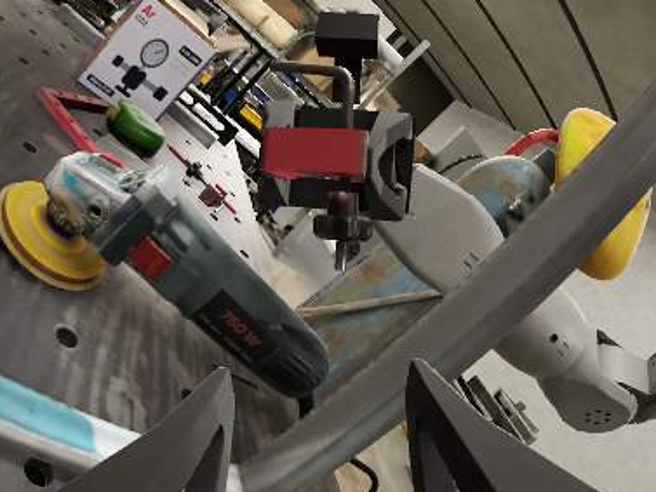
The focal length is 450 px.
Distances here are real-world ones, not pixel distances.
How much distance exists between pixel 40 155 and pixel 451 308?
387 millimetres

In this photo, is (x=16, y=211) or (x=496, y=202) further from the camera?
(x=496, y=202)

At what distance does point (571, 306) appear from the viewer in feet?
1.411

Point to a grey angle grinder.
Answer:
(147, 221)

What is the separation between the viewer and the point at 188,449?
0.075 meters

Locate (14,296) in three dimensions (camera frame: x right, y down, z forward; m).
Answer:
(-0.196, 0.031, 0.233)

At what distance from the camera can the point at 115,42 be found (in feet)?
1.803

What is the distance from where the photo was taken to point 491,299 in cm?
19.9

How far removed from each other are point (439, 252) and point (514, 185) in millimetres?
529

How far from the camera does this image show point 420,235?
1.294 feet

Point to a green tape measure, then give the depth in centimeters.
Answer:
[147, 138], 53.9 centimeters

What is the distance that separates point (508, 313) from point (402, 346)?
0.182 ft

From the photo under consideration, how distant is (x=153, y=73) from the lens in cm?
59.4

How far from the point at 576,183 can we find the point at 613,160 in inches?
0.88

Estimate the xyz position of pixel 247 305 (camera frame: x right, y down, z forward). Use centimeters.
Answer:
(-5.5, 4.0, 30.3)

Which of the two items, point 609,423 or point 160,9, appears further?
point 160,9

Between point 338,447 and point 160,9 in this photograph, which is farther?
point 160,9

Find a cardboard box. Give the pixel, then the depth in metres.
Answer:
[160, 37], 0.568 metres

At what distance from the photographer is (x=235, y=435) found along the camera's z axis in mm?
308

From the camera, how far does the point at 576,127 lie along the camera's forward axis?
79.2 centimetres
